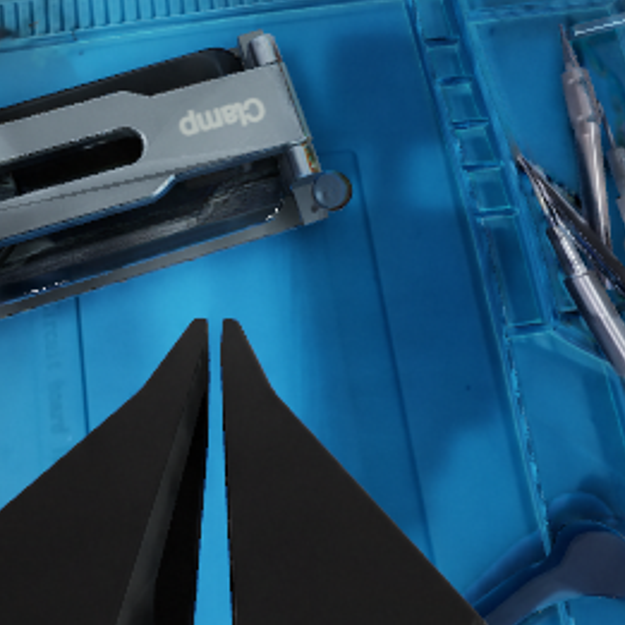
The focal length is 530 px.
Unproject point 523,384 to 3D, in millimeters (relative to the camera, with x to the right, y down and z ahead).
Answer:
(76, 23, 228)

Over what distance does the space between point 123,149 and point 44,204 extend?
0.042 metres

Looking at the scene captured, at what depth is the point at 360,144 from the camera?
216 mm

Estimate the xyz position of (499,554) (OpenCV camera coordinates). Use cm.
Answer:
(6.2, 8.0, 22.7)

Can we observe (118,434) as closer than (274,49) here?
Yes

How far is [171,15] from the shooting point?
0.202 m

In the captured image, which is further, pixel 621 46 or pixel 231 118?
pixel 621 46

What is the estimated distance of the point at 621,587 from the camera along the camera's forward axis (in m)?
0.213

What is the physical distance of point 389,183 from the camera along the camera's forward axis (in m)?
0.218

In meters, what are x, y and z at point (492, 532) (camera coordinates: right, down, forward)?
(0.060, 0.073, 0.226)

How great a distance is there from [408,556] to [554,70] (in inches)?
9.21

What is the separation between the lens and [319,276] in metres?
0.214

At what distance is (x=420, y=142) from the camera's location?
0.220 m

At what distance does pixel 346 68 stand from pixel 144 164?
0.342ft

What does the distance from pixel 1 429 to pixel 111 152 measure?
111 millimetres

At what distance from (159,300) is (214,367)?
0.108 ft

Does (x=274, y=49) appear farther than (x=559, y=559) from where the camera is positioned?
No

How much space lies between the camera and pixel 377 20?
0.711 ft

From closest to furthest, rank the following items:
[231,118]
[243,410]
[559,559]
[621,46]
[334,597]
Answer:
[334,597] < [243,410] < [231,118] < [559,559] < [621,46]

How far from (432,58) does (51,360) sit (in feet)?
0.650

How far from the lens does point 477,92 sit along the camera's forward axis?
22.0 centimetres

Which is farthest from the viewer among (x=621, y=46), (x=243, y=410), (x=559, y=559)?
(x=621, y=46)

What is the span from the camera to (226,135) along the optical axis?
0.165 meters
